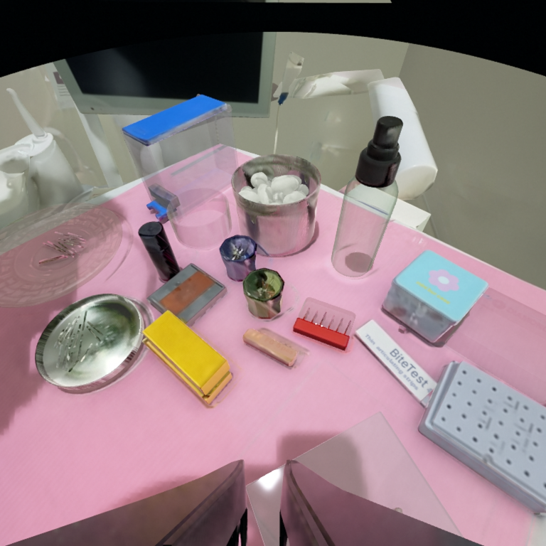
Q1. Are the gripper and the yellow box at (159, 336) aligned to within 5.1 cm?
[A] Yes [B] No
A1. [B]

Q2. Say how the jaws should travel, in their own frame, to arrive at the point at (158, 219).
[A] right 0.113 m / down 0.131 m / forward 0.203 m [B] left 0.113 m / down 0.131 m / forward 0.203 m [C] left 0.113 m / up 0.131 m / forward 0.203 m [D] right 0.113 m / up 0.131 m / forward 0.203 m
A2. [C]

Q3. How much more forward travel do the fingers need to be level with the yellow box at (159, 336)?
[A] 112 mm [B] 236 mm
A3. [A]

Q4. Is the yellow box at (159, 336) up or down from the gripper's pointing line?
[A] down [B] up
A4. [B]

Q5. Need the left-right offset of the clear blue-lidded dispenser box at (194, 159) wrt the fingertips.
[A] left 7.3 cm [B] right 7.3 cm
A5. [A]

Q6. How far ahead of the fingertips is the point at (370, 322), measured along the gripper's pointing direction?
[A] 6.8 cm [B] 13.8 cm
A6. [B]

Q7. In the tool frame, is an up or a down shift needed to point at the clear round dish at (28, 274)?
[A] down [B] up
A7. [B]

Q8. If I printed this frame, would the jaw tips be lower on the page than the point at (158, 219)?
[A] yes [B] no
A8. [A]

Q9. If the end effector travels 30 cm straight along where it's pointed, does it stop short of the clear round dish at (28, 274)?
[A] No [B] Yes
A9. [A]

